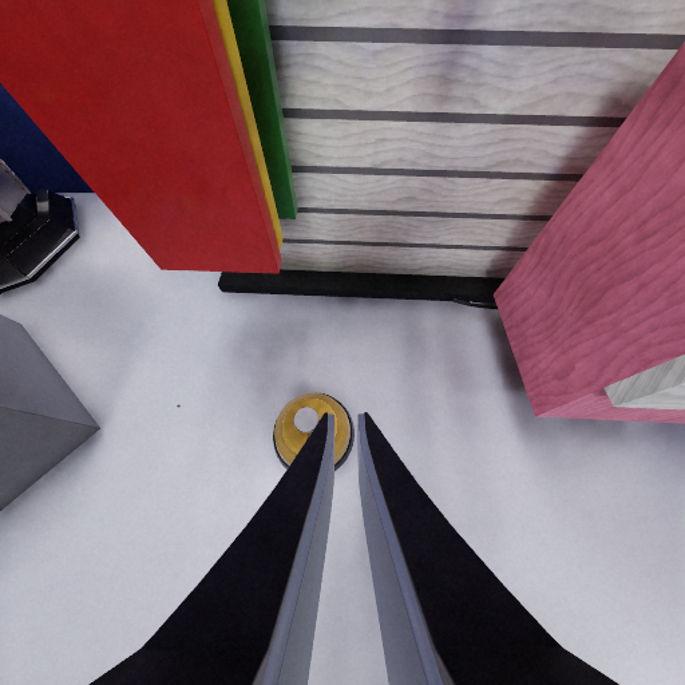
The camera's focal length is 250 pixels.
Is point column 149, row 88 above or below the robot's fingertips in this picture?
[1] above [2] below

[1]

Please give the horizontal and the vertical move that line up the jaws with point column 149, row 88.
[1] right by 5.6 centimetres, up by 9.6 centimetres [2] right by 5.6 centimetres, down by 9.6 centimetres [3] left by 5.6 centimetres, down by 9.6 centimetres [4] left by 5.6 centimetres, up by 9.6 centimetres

[4]

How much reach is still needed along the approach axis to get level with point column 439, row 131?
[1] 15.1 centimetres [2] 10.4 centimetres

[2]

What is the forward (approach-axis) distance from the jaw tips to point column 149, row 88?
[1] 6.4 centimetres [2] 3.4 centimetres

[2]

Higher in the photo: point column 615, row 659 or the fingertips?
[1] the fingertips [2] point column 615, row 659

[1]

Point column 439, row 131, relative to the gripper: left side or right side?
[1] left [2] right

[2]

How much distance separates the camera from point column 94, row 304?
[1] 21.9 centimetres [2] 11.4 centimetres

[1]

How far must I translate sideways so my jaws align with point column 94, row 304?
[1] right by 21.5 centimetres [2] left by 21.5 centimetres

[2]

